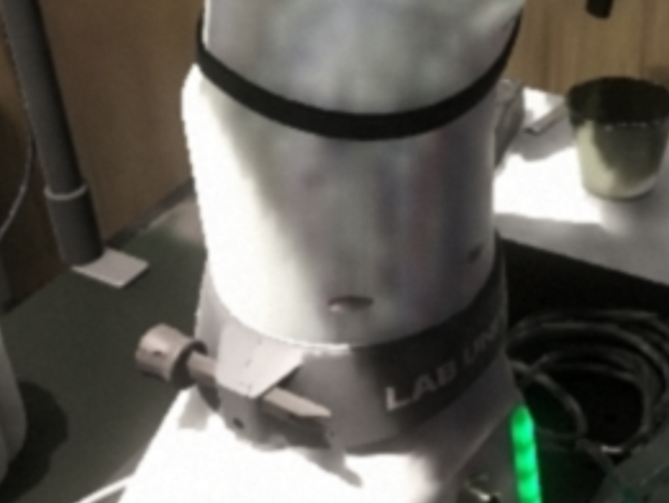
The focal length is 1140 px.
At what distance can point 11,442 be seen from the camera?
2.059ft

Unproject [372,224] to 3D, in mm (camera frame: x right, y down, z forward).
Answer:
(13, -9, 374)

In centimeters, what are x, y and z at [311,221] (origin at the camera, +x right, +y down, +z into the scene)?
(-0.7, -1.0, 37.4)

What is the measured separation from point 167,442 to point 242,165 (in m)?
0.133

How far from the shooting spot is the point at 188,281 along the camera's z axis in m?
0.767

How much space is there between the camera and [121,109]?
1.553m

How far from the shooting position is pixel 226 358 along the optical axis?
0.417m

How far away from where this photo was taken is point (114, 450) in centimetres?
64.6

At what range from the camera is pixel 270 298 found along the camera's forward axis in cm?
40.3

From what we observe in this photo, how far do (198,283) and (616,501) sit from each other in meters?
0.342

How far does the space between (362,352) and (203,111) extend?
102 millimetres

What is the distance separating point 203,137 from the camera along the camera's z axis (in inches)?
14.99

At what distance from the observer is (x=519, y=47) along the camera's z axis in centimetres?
109.3

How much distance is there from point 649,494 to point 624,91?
291 mm
